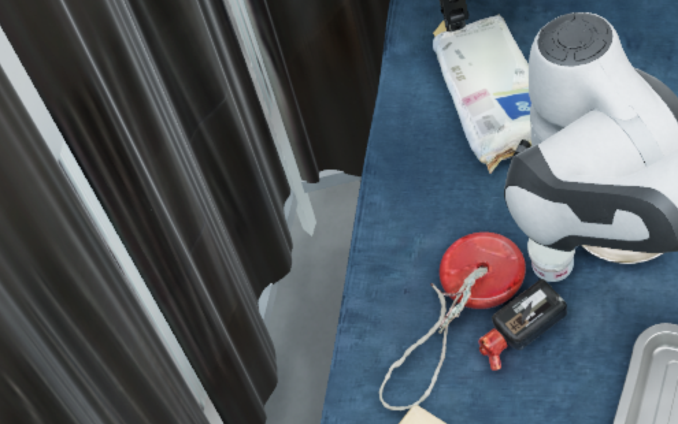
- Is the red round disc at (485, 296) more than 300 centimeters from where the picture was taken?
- nope
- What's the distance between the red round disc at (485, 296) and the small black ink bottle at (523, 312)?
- around 5 centimeters
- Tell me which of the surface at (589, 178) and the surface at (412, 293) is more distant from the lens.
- the surface at (412, 293)
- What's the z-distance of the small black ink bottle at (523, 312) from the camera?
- around 178 centimeters
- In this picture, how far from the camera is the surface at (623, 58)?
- around 145 centimeters
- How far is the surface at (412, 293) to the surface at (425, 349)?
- around 7 centimeters
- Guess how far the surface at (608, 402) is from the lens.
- around 175 centimeters
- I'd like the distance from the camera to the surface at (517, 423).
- around 175 centimeters
